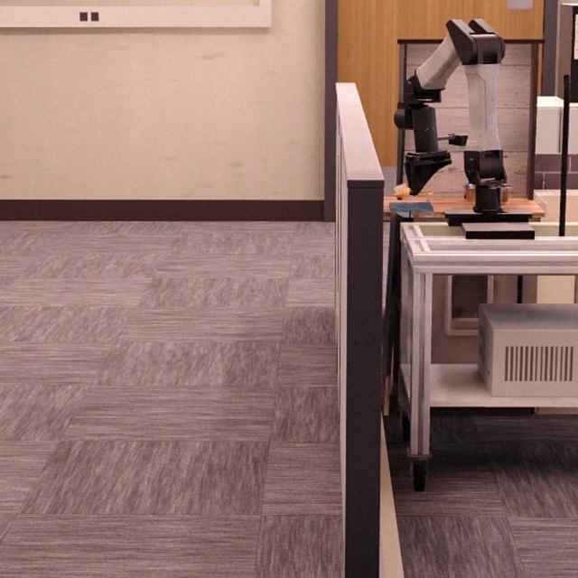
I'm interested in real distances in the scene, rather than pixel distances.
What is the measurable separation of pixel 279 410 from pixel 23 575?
1.181 m

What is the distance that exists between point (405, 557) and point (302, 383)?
127.6cm

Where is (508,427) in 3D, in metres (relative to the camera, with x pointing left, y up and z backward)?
(-0.538, -0.339, -3.686)

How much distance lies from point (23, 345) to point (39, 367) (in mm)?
274

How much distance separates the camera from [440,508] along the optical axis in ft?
10.251

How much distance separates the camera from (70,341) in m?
4.566

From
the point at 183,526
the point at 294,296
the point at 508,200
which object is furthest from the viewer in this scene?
the point at 294,296

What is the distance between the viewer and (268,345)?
4.519 metres

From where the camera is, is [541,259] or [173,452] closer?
[541,259]

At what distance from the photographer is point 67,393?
13.112 feet

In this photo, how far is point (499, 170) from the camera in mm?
3436

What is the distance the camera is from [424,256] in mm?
3121

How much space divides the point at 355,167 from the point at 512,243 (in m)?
0.756

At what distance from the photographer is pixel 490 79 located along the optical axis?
11.154 ft

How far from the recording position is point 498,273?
123.15 inches

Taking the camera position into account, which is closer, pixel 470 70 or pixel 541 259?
pixel 541 259

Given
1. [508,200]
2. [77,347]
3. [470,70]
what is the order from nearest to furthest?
[470,70] < [508,200] < [77,347]

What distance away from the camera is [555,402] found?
10.572 feet

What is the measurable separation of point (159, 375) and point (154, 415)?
39.9cm

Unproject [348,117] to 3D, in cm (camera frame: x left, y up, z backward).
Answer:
(-14.2, 41.2, -362.6)

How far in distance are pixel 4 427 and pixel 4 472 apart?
0.352 metres

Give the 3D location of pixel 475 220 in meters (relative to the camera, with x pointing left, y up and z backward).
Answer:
(-0.424, 0.155, -3.426)

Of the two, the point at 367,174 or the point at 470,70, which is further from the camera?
the point at 470,70
